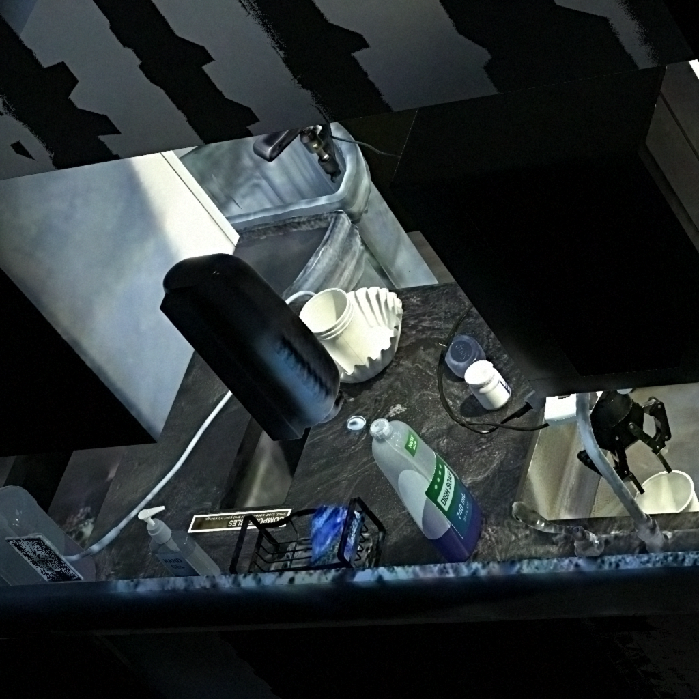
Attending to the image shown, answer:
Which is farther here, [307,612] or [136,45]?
[307,612]

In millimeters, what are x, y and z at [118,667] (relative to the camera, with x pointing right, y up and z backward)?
(-362, -497, -3847)

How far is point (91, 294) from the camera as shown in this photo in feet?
10.285

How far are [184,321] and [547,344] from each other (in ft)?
1.488

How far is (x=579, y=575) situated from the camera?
3210mm

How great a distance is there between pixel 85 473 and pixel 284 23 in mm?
1626

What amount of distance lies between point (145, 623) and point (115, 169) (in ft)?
2.638

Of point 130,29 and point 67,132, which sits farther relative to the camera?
point 67,132

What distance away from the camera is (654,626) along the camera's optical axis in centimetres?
328.0

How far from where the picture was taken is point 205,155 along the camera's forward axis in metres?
4.669

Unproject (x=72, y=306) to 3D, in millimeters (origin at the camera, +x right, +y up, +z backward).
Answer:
(-350, 55, -3100)

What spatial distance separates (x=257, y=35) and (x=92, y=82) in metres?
0.233

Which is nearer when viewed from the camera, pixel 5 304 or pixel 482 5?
pixel 482 5

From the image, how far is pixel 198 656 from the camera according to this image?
3737mm

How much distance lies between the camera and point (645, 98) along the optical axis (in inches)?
102.06

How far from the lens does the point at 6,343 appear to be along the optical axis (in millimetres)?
3126

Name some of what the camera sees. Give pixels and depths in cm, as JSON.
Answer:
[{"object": "hand gel pump bottle", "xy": [177, 543], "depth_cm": 361.6}, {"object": "dish soap bottle", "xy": [439, 495], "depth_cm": 337.8}, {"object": "white cable", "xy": [217, 409], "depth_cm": 388.3}, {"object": "faucet handle", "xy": [524, 515], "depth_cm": 332.6}, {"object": "sponge caddy", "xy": [353, 502], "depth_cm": 350.6}]

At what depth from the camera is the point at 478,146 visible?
8.800ft
